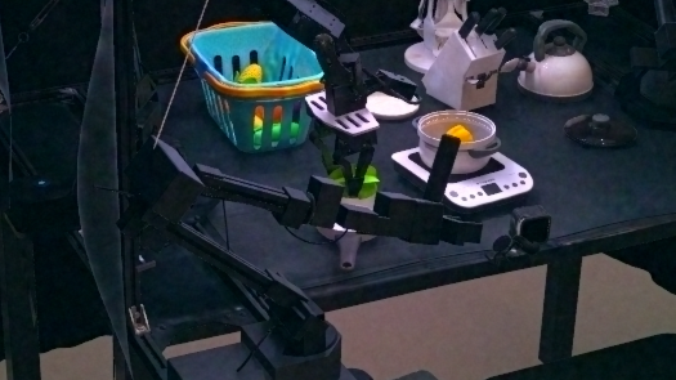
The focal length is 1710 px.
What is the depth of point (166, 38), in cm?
288.1
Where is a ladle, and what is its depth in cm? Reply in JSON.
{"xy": [416, 26], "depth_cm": 295.1}
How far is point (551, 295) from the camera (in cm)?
344.8
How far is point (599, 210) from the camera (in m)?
2.496
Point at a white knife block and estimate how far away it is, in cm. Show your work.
Position in the image: (466, 95)
Edges: (432, 62), (496, 76)
Size in the image = √((496 − 432)² + (76 − 62)²) = 66 px
Real size ≈ 10.7 cm
Depth = focal length × real size ÷ size in the image = 1710 × 10.7 ÷ 66 = 277.2 cm
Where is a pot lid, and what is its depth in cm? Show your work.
Position in the image: (586, 130)
Edges: (562, 130), (636, 130)
Size in the image = 636 − 562 = 74 px
Real size ≈ 11.6 cm
Depth = focal length × real size ÷ size in the image = 1710 × 11.6 ÷ 74 = 268.1 cm
